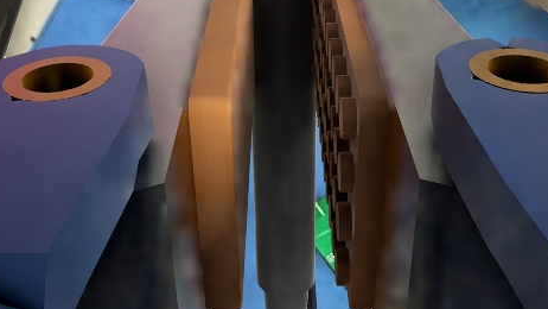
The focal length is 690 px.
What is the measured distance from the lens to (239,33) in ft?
0.197

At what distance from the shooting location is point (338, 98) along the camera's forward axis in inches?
2.12

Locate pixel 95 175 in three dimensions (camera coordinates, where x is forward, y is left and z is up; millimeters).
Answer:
(31, 8, -1)

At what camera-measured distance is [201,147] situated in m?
0.050

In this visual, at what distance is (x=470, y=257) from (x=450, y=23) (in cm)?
2.5

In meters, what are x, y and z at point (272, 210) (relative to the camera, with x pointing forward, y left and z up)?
(0.102, 0.000, -0.008)

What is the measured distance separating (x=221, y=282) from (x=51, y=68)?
0.024 metres

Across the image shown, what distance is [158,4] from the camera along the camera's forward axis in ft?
0.209

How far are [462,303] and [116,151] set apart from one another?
0.022 metres

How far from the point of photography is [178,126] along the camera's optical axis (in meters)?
0.044

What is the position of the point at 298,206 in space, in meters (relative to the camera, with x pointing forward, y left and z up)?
(0.102, -0.004, -0.008)

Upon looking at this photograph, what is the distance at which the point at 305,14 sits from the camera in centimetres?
9.4

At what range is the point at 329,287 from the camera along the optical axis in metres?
0.348

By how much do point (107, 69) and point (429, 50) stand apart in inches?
1.01

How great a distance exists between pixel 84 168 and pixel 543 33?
303 millimetres

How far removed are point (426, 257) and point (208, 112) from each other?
0.018m

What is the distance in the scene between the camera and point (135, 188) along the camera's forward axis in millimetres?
38

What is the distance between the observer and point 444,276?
40 millimetres
